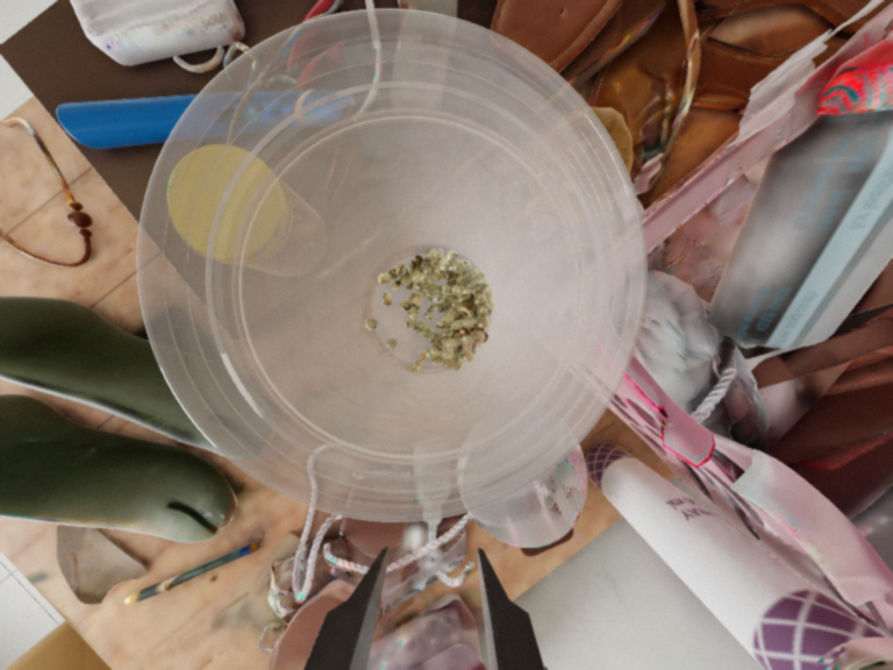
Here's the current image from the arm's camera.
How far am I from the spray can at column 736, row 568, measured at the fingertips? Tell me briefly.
roughly 0.162 m

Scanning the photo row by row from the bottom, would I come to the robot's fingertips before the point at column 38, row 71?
Yep.

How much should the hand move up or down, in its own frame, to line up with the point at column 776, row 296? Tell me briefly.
Shift 0.122 m up to line up.

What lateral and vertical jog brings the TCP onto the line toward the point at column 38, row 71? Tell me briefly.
Translate 0.300 m left and 0.297 m up.

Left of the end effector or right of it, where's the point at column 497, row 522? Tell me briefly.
From what I can see, right.

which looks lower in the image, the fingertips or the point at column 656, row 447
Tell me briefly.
In the image, the fingertips appear lower than the point at column 656, row 447.

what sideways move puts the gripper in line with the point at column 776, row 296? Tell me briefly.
From here, 0.180 m right.

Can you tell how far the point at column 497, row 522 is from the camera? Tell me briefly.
0.211 m or so.

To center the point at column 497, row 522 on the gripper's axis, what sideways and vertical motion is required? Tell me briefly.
Shift 0.048 m right and 0.055 m down.

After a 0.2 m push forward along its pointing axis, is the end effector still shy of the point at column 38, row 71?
Nope.

